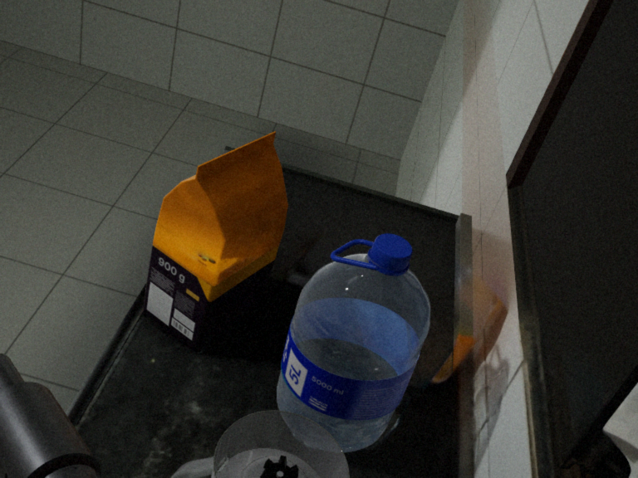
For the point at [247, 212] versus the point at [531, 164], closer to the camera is the point at [247, 212].
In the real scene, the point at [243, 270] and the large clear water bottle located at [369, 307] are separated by 26 cm, point to point.
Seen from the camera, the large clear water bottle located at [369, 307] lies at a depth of 84 cm.
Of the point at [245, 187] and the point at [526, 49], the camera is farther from the point at [526, 49].
